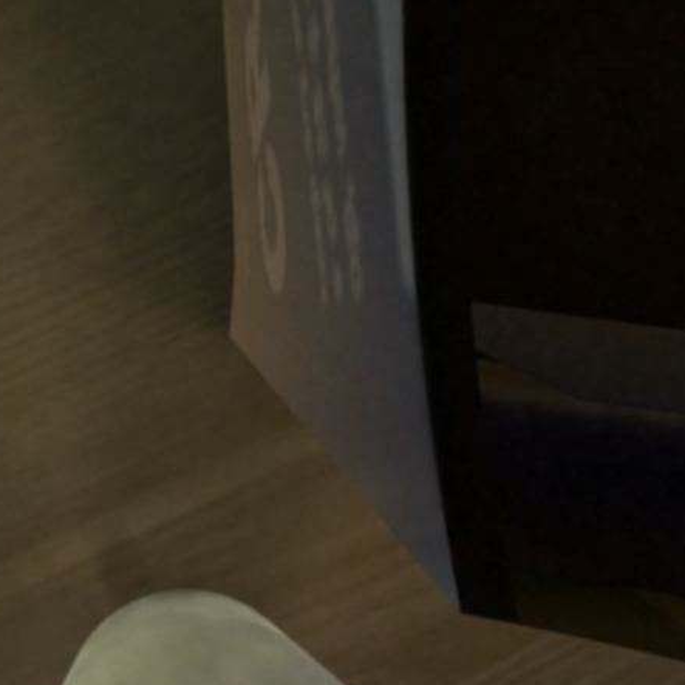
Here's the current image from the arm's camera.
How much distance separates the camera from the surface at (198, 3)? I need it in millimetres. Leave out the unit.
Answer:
220
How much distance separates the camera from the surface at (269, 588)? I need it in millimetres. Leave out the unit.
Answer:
225
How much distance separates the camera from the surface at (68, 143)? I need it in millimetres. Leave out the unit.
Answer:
215
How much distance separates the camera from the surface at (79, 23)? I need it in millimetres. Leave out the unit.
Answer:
215
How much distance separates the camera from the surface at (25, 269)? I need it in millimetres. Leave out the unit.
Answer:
213
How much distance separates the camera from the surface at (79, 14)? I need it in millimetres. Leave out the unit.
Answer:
215
